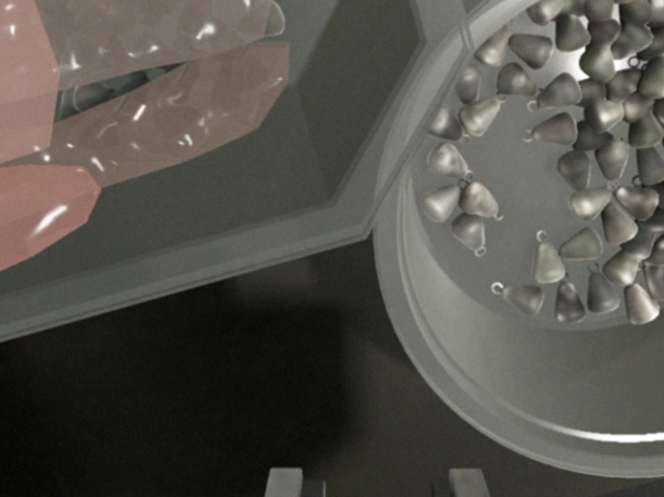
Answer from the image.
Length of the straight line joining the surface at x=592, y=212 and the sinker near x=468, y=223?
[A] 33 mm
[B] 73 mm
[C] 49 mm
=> [A]
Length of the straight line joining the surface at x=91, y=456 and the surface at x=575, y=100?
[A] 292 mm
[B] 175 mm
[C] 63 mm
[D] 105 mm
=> [B]
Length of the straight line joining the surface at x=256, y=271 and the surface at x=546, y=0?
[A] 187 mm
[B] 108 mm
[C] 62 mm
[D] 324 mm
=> [B]
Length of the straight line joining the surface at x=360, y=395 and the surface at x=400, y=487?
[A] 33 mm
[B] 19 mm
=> [A]
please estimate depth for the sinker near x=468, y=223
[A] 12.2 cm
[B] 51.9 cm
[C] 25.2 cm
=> [C]
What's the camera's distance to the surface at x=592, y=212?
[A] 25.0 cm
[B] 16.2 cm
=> [A]
